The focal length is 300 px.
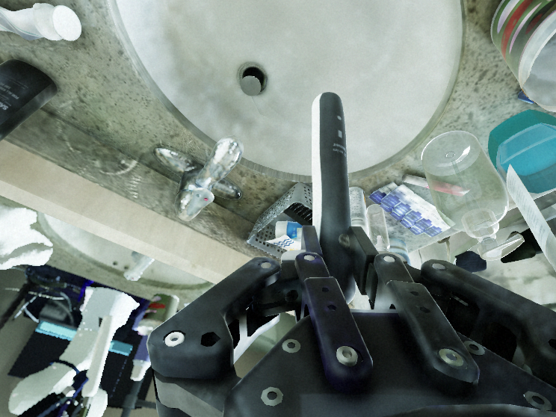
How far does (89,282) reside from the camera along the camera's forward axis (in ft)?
1.250

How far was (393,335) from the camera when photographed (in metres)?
0.087

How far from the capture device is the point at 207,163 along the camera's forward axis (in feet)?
1.277

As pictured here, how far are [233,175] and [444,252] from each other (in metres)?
1.022

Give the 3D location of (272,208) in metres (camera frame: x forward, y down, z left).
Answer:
(0.525, -0.001, 0.010)

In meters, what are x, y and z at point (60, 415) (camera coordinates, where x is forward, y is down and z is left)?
(0.308, 0.213, 0.223)

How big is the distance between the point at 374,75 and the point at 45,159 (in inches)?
19.19

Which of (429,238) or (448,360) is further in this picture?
(429,238)

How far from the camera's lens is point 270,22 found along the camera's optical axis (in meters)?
0.454

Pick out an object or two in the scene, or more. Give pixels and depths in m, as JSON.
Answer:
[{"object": "storage container", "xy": [300, 197], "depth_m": 0.457}, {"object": "tap lever", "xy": [191, 208], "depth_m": 0.386}, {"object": "clear bottle", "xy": [456, 190], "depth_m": 0.337}, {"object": "white toothpaste tube", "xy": [24, 27], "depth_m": 0.331}]

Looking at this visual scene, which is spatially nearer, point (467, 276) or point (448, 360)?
point (448, 360)

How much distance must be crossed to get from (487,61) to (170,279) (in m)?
0.490

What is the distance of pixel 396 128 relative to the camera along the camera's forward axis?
18.16 inches

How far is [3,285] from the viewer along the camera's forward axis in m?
0.330

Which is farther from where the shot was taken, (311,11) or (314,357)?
(311,11)

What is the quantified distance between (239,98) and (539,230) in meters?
0.472

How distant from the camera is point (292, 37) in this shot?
18.35 inches

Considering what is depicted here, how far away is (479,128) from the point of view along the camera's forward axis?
0.391 metres
